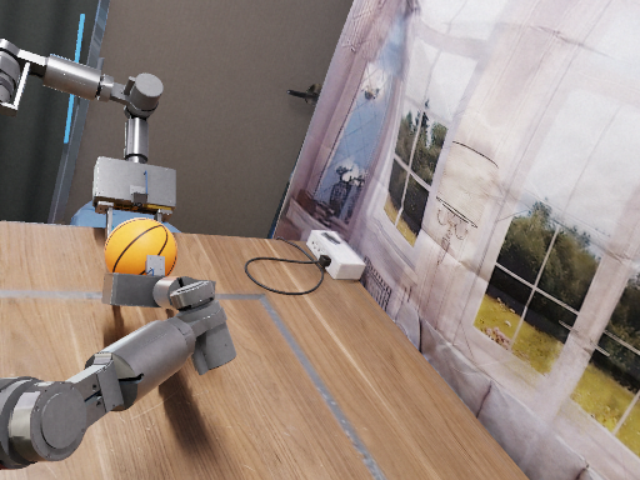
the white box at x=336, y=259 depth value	1.29 meters
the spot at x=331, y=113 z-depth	1.42 meters
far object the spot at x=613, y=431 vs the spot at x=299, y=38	the spot at x=299, y=38
